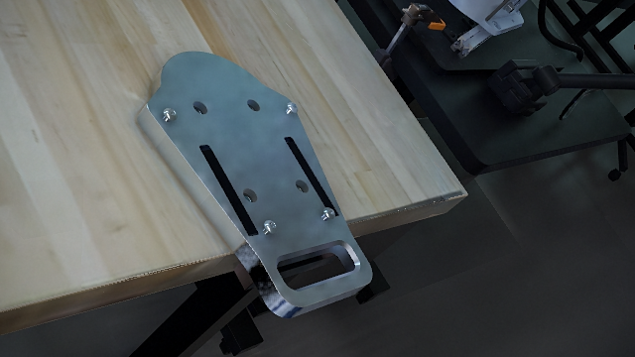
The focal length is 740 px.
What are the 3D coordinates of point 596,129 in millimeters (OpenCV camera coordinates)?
(500, -88, 1334)

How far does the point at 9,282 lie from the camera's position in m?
0.497

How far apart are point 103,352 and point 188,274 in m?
0.812

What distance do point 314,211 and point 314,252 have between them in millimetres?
44

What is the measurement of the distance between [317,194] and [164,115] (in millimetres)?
166

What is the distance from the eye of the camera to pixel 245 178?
2.204 ft

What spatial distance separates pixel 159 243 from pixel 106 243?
4.5cm

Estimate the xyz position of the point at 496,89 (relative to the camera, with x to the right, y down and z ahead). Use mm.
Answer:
(272, -135, 1132)

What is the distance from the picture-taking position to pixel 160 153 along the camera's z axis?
654 mm

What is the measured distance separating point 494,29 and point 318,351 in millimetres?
852

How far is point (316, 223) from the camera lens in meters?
0.694

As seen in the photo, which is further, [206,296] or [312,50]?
[206,296]

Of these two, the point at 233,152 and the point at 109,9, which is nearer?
the point at 233,152

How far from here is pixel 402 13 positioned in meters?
1.070

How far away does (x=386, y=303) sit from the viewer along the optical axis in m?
1.908

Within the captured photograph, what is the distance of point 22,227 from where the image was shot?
0.527 m

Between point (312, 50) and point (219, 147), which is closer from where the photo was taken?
point (219, 147)

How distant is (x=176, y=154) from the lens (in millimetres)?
643

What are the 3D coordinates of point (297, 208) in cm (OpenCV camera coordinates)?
(-1.9, 2.8, 69.0)

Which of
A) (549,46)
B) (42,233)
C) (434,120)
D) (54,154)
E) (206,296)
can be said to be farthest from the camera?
(549,46)

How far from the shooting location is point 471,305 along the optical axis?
6.998 feet

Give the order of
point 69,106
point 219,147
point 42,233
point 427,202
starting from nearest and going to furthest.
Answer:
point 42,233, point 69,106, point 219,147, point 427,202

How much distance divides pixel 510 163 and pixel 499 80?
0.476ft
